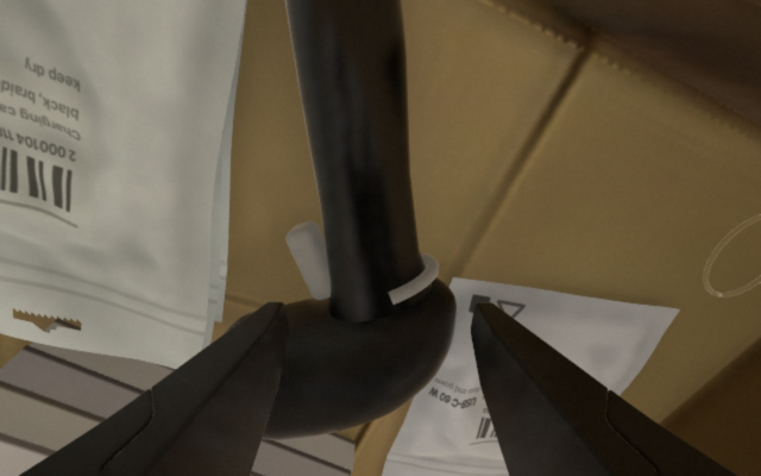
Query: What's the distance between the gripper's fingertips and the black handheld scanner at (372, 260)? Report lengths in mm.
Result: Something like 30 millimetres.
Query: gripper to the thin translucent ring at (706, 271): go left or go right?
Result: My answer: right.
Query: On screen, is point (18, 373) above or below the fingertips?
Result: Point (18, 373) appears below the fingertips in the photo.
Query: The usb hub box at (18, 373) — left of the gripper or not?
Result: Yes.
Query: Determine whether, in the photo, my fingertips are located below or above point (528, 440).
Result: In the photo, the fingertips are above point (528, 440).
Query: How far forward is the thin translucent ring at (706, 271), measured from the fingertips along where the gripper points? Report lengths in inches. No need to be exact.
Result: Something like 2 inches.
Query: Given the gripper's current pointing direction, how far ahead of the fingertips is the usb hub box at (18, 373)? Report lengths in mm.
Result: 34 millimetres in the pointing direction.
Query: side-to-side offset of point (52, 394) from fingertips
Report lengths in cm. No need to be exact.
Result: It comes to 14 centimetres left.
